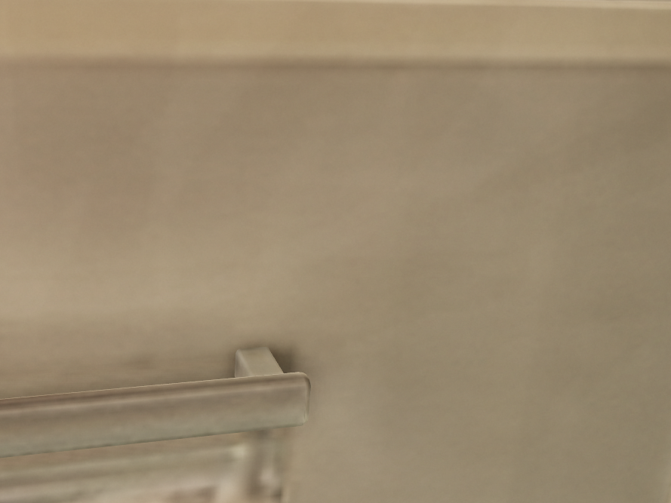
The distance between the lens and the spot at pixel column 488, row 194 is 25 centimetres.
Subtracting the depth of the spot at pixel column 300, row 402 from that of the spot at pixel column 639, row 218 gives 4 centimetres.
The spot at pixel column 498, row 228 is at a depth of 26 centimetres.
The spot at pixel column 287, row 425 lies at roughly 23 centimetres from the camera.
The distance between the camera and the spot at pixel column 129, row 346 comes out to 24 centimetres.
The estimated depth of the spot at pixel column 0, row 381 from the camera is 23 centimetres.
